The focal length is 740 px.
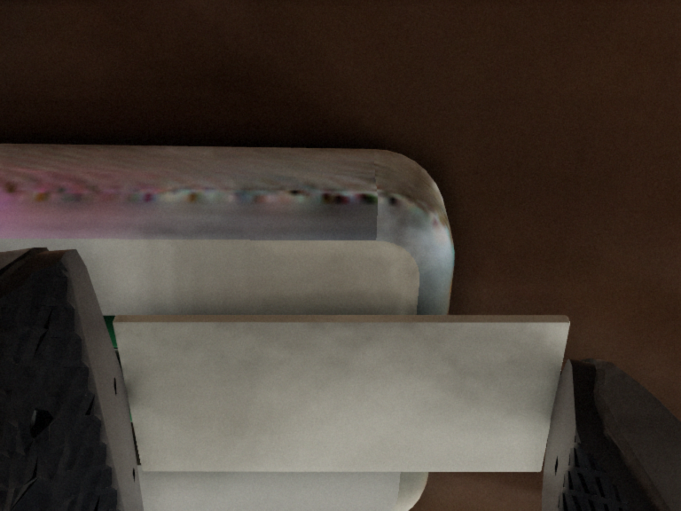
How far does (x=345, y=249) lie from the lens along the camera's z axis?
8.6 centimetres

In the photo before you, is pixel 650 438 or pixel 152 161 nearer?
pixel 650 438

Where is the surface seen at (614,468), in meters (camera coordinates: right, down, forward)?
(0.024, 0.018, 0.064)

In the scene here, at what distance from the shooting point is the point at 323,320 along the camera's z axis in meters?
0.082

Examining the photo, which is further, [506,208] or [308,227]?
[506,208]

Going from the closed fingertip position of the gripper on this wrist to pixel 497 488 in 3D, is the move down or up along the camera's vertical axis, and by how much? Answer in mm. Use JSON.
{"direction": "down", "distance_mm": 26}

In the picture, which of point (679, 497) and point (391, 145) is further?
point (391, 145)

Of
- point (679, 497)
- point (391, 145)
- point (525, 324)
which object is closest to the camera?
point (679, 497)

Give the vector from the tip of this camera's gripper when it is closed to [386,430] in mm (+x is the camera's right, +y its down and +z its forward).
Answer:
(5, 6, 1)

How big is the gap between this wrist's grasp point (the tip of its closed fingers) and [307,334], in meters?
0.010

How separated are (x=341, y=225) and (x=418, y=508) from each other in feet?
0.231

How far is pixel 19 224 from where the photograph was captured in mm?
85

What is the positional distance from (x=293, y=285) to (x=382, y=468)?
26 millimetres

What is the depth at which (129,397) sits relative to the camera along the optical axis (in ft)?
0.287

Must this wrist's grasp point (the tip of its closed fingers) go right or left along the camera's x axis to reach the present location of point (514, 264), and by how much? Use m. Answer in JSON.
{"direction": "right", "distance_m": 0.026}

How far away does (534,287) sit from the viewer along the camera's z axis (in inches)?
4.42

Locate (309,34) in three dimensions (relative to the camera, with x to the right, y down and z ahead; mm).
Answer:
(-4, -28, 95)

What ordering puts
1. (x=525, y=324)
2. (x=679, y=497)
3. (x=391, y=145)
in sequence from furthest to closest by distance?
(x=391, y=145) > (x=525, y=324) > (x=679, y=497)

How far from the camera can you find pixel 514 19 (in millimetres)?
94

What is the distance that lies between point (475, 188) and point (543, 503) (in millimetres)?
43

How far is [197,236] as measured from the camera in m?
0.085

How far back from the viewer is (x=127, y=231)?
0.085m

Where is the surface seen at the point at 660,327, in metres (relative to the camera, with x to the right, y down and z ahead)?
(0.050, 0.011, 0.116)

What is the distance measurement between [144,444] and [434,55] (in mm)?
61

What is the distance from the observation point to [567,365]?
0.081 m

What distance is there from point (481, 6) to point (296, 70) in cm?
2.5
